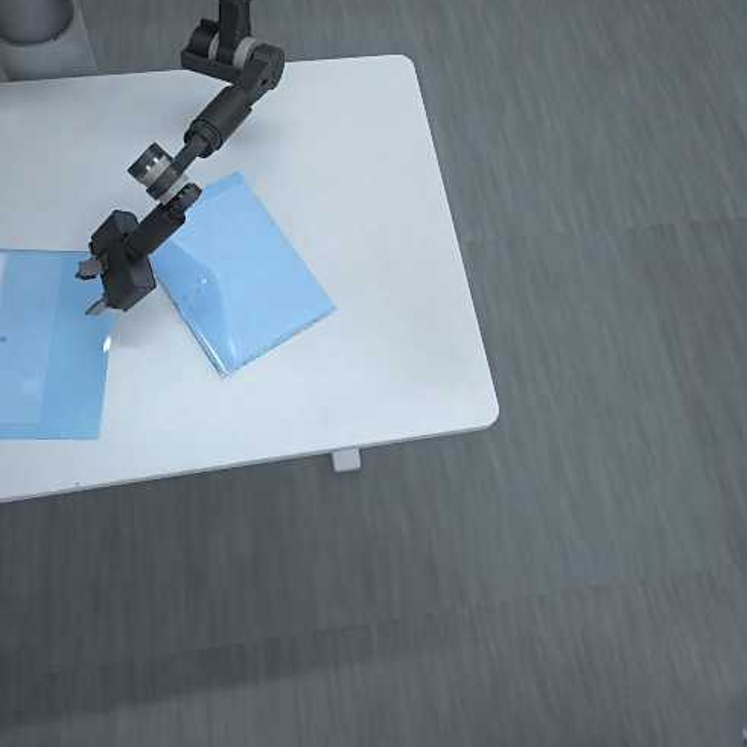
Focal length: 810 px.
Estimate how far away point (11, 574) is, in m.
1.91
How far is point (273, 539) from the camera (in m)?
2.00
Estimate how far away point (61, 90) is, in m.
1.56
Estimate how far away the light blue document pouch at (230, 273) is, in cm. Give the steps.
True size ≈ 23.9 cm
Opposite edges: (176, 309), (287, 238)
Size in pixels = √((287 − 176)² + (309 − 238)²) = 132 px
Depth = focal length × true size / size in pixels = 810 × 23.9 / 132 = 146.7 cm
